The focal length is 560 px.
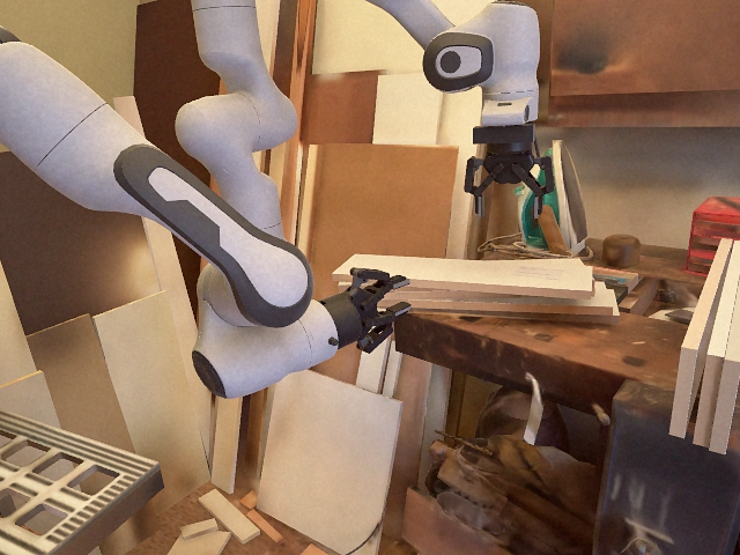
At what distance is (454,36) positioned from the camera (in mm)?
866

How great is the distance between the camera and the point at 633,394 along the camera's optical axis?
74.4 centimetres

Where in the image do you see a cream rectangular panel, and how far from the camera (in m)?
(311, 452), 1.600 m

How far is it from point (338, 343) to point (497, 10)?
0.548m

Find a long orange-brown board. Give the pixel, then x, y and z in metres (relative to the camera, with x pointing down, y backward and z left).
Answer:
(295, 163), at (-0.343, -1.685, 0.225)

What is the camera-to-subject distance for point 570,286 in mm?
895

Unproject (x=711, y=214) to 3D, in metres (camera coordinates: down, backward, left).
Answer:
(-0.118, -1.076, -0.640)

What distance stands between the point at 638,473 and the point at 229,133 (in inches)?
31.81

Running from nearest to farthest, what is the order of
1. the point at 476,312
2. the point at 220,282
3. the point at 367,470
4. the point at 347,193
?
1. the point at 220,282
2. the point at 476,312
3. the point at 367,470
4. the point at 347,193

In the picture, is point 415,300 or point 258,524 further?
point 258,524

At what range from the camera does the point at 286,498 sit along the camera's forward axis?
5.374ft

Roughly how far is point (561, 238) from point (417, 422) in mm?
615

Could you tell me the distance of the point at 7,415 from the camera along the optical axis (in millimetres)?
708

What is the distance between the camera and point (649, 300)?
3.576ft

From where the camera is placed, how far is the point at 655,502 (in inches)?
28.71

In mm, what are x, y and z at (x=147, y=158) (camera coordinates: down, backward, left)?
(-124, -579, 232)

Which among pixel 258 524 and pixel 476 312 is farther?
pixel 258 524

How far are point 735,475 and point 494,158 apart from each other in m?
0.558

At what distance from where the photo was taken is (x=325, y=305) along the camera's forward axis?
2.539 feet
